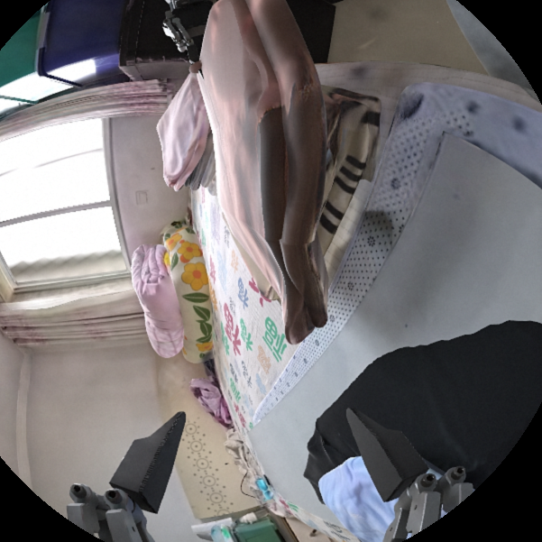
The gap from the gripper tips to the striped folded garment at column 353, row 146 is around 221 mm.
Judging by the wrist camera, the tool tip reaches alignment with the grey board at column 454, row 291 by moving up.
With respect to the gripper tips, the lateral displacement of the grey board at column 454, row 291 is 129 mm to the right.
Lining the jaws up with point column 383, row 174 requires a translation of 100 mm to the right and 150 mm up.
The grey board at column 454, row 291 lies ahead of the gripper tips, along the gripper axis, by 5 mm.
